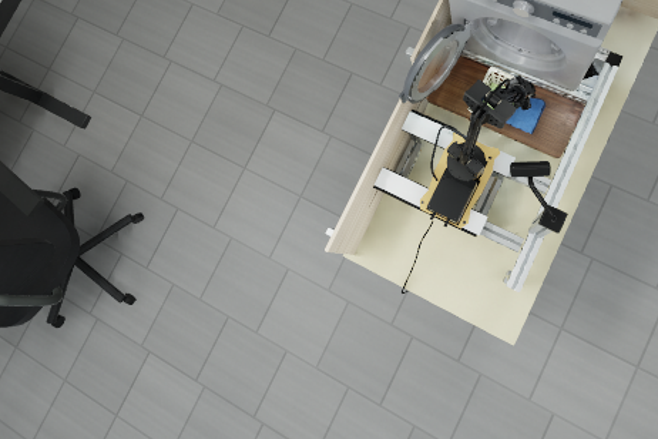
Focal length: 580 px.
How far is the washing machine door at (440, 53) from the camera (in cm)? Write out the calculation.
Real size ≈ 22.9 cm
Edges: (408, 102), (460, 24)
Size in the image = √((460 − 408)² + (102 − 24)²) = 94 px
Depth = focal length × real size / size in the image = 580 × 22.9 / 94 = 141.3 cm
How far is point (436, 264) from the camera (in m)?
1.73
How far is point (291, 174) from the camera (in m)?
2.62
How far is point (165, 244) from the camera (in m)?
2.67
